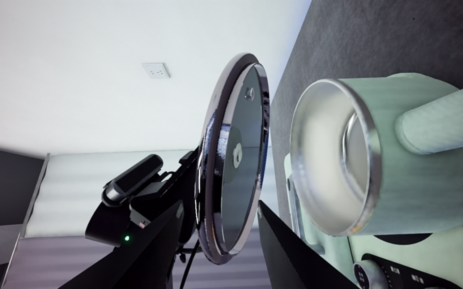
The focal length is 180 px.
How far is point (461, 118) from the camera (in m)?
0.09
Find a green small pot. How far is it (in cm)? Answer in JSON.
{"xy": [400, 127], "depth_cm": 11.6}
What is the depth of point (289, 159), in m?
0.44
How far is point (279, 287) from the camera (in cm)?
7.1
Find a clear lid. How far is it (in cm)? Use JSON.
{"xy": [223, 163], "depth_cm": 8.0}
